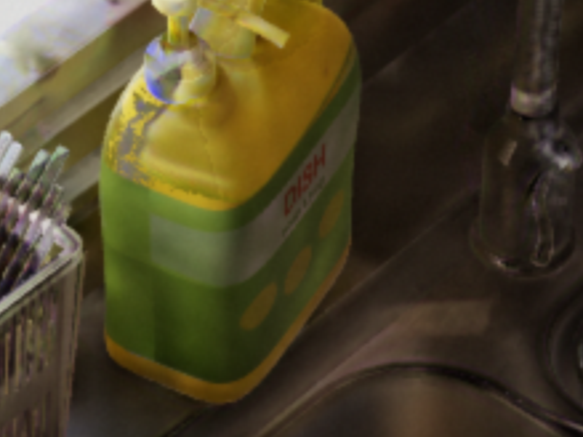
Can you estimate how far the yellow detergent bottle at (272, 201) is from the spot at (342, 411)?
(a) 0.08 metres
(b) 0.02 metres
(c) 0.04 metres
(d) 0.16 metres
(d) 0.16 metres
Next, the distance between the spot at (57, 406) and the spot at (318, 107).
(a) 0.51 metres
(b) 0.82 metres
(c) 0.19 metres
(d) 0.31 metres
(c) 0.19 metres
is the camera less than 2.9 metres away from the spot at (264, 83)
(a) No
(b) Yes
(b) Yes
